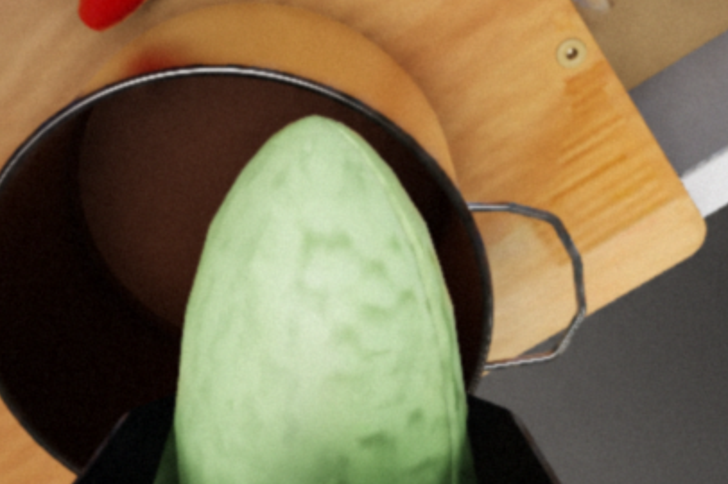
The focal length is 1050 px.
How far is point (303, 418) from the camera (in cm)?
13.5
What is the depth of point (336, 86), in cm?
18.5
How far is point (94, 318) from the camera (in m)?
0.250
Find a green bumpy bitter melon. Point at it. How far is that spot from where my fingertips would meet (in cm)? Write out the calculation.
Where the fingertips would meet: pixel (322, 454), depth ~ 16.8 cm
Green bumpy bitter melon: pixel (303, 393), depth ~ 13.5 cm
Ahead = object depth - fingertip depth = 13.5 - 16.8 = -3.3 cm
Right of the fingertips ~ -0.1 cm
Down from the fingertips ~ -1.3 cm
Straight-line distance = sqrt(ahead**2 + right**2 + down**2) = sqrt((-3.3)**2 + (-0.1)**2 + (-1.3)**2) = 3.5 cm
